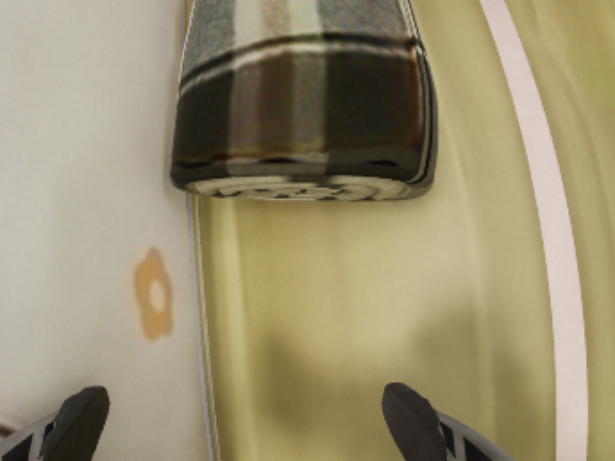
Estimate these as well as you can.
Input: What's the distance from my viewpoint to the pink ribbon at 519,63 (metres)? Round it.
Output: I'd say 0.22 m.
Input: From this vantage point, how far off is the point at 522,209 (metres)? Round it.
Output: Close to 0.21 m.
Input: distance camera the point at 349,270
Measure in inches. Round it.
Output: It's roughly 9 in from the lens.
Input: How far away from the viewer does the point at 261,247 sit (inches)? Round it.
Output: 10 in or so.
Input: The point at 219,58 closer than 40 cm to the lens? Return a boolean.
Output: true
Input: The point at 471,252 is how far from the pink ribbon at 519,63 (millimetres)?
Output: Around 112 mm.
